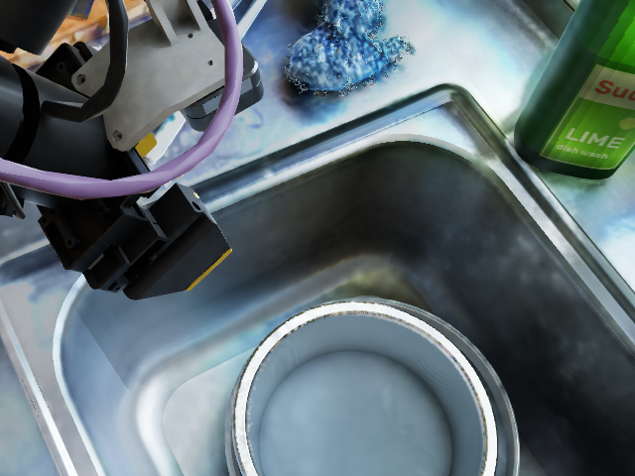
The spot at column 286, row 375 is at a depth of 24.0 inches.
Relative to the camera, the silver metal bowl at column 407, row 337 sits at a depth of 23.9 inches.
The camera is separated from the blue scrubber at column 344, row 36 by 23.0 inches.
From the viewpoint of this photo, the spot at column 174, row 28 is 14.2 inches away.
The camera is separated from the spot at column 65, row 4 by 11.4 inches.
